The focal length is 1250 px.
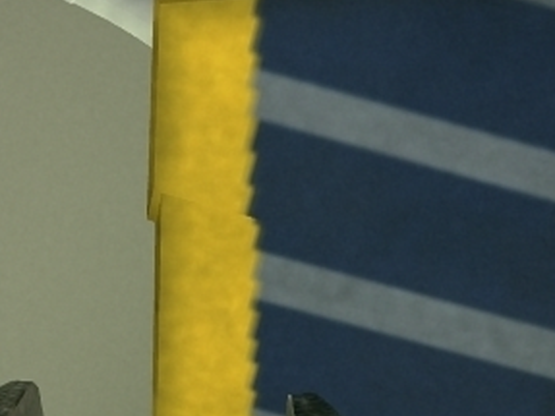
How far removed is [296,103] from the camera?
6.70 inches

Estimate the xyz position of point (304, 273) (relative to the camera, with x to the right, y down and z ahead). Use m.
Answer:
(0.004, 0.010, 0.180)

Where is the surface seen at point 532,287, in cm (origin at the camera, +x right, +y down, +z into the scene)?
(3.6, 1.1, 17.8)

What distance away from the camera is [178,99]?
17.1 centimetres

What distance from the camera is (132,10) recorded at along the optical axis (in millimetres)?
494

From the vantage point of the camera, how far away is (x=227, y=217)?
0.583ft

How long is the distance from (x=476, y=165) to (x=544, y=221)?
1.3cm

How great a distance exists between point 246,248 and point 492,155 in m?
0.04

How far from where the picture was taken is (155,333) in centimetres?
18.9

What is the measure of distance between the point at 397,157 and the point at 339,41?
1.8 cm

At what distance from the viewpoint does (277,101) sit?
0.17 meters

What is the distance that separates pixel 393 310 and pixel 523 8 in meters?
0.05

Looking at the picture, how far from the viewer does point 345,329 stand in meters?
0.18

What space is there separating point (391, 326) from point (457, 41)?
4.4 centimetres

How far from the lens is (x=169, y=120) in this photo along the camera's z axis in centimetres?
17.3

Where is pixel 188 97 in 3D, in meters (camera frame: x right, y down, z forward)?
(-0.012, -0.015, 0.171)

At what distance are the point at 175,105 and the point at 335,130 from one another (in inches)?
0.88

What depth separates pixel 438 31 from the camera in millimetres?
165
